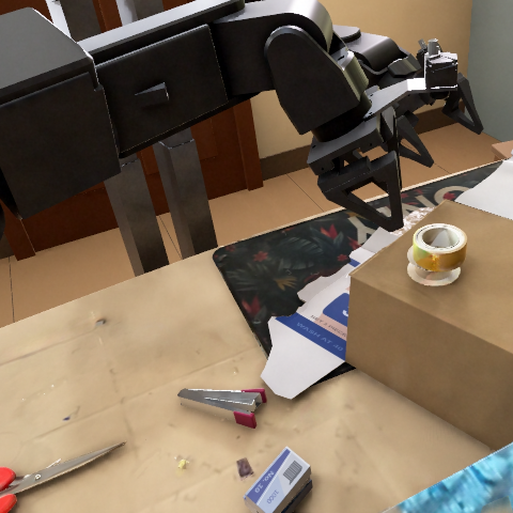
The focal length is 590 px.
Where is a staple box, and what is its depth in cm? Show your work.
Position in the image: (281, 475)
Edge pixels: (264, 471), (293, 496)
Size in pixels = √((293 - 264)² + (496 - 471)²) = 38 px
Actual size ≈ 3.5 cm
Distance = focal length × actual size / size in pixels = 590 × 3.5 / 38 = 54.3 cm
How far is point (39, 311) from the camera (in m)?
2.021
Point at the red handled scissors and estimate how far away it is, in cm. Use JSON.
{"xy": [1, 481], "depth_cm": 58.9}
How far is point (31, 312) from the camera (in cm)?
202.0
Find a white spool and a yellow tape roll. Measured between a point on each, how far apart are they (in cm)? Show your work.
White spool: at (451, 276), depth ≈ 58.8 cm
Yellow tape roll: at (420, 253), depth ≈ 56.6 cm
Offset in the image plane ≈ 4.2 cm
Depth offset = 58.8 - 56.6 = 2.2 cm
Total distance = √(offset in the image plane² + depth offset²) = √(4.2² + 2.2²) = 4.7 cm
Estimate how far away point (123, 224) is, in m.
0.964
